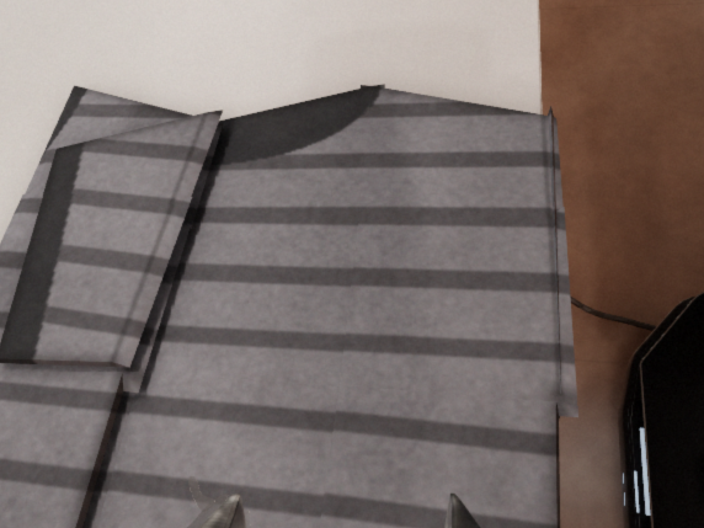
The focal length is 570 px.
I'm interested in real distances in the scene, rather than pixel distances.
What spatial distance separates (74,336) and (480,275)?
15.1 cm

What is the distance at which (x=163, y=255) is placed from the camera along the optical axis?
8.87 inches

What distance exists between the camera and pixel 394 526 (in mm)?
178

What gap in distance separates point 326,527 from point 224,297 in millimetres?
90

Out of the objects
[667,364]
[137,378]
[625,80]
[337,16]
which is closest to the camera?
[137,378]

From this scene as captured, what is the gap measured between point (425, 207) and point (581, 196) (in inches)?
36.35

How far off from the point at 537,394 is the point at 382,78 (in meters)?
0.156

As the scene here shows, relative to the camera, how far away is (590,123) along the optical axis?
1117mm

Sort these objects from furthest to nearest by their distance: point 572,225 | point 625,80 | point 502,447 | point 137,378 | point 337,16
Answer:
point 625,80
point 572,225
point 337,16
point 137,378
point 502,447

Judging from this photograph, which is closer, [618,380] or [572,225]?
[618,380]

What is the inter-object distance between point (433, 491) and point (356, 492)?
0.025 m

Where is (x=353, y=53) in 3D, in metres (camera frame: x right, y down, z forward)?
(0.001, -0.100, 0.273)

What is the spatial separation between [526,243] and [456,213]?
0.029 meters

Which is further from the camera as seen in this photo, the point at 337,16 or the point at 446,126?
the point at 337,16

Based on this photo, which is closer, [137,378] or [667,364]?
[137,378]

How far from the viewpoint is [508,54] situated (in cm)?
25.8

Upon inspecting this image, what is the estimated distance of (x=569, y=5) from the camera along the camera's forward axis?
1.258 metres

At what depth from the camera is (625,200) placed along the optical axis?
1.036 m

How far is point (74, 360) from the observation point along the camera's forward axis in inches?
8.28

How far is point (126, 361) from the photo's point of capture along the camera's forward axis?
0.684 ft

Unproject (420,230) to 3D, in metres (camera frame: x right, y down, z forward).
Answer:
(0.026, -0.013, 0.220)

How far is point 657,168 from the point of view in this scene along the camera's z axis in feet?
3.455

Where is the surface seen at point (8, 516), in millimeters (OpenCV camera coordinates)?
(-114, 84, 194)
